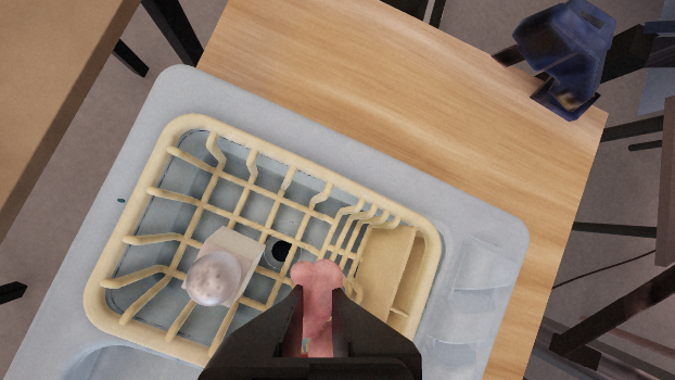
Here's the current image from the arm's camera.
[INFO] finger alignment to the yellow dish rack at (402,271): right: 5.2 cm, up: 0.6 cm
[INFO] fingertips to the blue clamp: right: 20.3 cm, up: 16.6 cm, forward: 7.1 cm
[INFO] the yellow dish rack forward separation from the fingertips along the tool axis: 1.8 cm
